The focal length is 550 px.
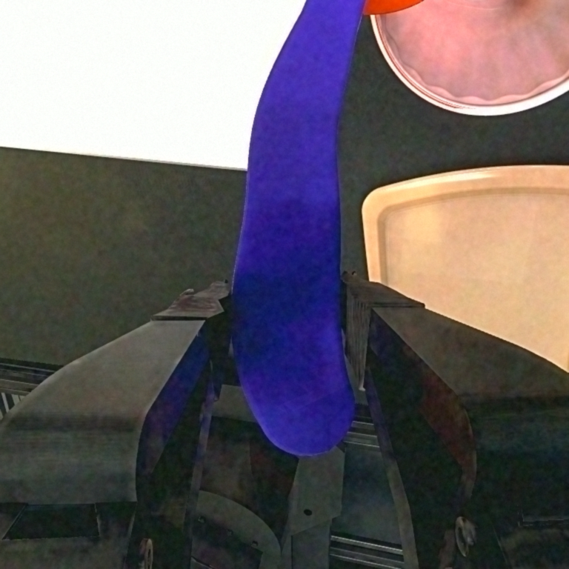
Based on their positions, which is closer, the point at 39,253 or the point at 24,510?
the point at 24,510

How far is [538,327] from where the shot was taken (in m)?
0.40

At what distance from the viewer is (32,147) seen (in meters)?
0.41

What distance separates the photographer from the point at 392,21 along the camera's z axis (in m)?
0.24

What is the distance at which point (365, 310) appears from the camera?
119 mm

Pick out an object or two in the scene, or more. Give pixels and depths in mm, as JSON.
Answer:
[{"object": "utensil", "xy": [281, 361], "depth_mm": 132}]

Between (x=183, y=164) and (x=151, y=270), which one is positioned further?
(x=151, y=270)

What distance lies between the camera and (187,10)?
0.33 meters

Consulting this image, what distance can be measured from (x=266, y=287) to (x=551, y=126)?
0.27 meters

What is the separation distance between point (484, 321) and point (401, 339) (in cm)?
33.2

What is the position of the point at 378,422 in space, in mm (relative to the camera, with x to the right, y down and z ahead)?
(21, 30, 119)

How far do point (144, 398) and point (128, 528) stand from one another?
17 millimetres

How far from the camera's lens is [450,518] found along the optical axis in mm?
81

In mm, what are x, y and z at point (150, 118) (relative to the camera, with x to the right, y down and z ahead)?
(-92, -113, 374)

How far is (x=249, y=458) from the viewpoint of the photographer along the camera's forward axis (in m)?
0.44

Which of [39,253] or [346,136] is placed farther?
[39,253]

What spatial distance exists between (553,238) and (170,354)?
1.091 ft

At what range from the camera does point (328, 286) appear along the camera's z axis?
0.446 ft
